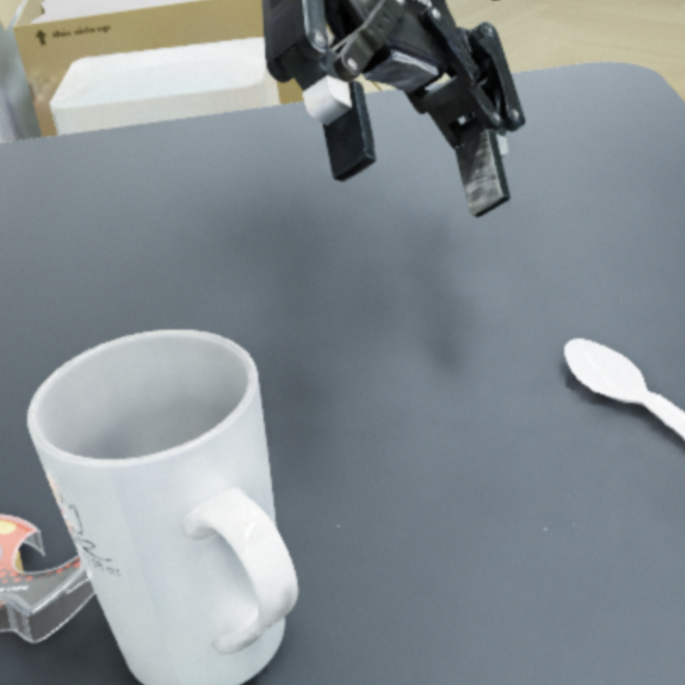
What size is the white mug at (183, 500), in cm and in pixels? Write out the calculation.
Actual size ≈ 14.5 cm
Edge pixels: (118, 338), (253, 676)
Size in the image = √((253 - 118)² + (676 - 338)²) = 364 px
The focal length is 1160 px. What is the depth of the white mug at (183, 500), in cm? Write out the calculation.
Distance = focal length · actual size / size in the image = 1160 · 14.5 / 364 = 46.2 cm
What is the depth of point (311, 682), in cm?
46.6
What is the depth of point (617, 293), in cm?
68.6
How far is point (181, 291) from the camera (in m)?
0.750
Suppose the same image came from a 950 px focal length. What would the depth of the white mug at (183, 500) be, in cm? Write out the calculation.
Distance = focal length · actual size / size in the image = 950 · 14.5 / 364 = 37.8 cm
